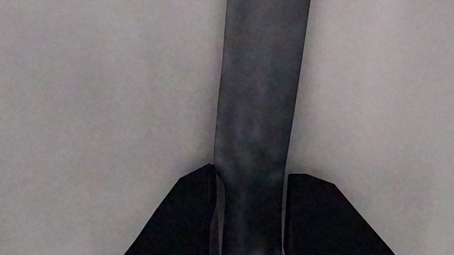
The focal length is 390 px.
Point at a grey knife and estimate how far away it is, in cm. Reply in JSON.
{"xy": [260, 10], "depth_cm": 8.1}
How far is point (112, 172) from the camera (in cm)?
11.0
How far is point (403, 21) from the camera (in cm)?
9.6
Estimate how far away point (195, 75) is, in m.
0.100
